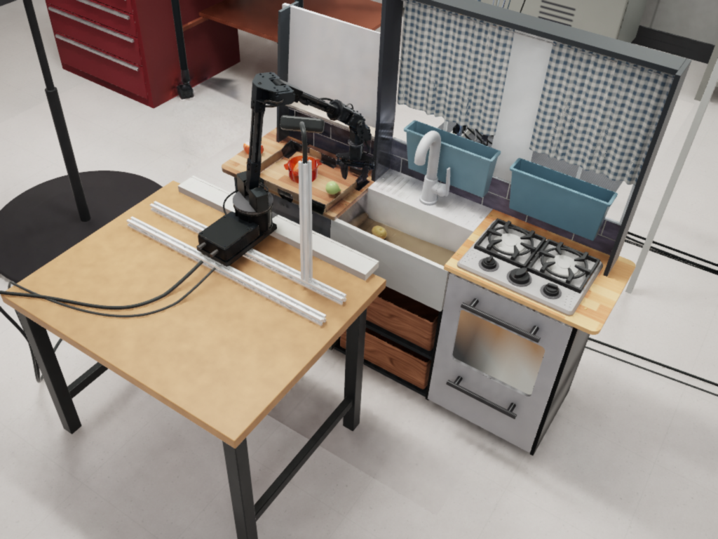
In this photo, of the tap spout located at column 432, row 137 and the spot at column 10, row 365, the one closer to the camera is the tap spout located at column 432, row 137.
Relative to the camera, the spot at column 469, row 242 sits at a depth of one hundred eighty-one centimetres.
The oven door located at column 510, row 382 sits one hundred eighty-five centimetres from the camera.
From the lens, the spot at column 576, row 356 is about one hundred eighty-seven centimetres away.
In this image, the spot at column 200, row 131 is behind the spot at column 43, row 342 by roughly one hundred thirty-nine centimetres.
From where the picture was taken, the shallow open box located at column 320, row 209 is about one hundred eighty-seven centimetres away.
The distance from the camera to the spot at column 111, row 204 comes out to two hundred sixty-five centimetres.
